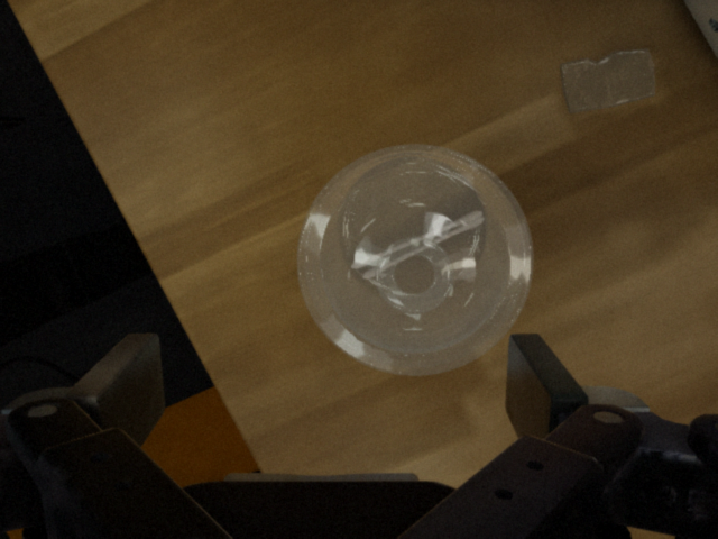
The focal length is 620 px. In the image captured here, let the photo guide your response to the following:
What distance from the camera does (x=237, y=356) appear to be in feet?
1.209

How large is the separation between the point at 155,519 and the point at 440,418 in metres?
0.308

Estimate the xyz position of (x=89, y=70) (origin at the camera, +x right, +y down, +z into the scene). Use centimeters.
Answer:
(-14.7, -10.8, 34.0)

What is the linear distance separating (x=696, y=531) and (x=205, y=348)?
0.302 meters

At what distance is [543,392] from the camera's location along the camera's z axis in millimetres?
124

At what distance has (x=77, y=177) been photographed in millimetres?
1112

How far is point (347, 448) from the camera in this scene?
1.234 ft

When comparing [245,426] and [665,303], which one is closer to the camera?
[665,303]

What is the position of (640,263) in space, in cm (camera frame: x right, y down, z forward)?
(15.3, -0.3, 34.1)

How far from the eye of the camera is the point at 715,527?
0.104 meters

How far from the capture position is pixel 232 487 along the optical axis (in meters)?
0.090

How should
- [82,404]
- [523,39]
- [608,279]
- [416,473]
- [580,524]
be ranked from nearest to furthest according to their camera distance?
[580,524], [82,404], [523,39], [608,279], [416,473]

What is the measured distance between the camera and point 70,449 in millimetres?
89

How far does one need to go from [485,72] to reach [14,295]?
0.508 meters

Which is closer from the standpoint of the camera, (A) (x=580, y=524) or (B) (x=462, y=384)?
(A) (x=580, y=524)

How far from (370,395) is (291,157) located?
0.145 meters

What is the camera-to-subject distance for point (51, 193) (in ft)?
3.681
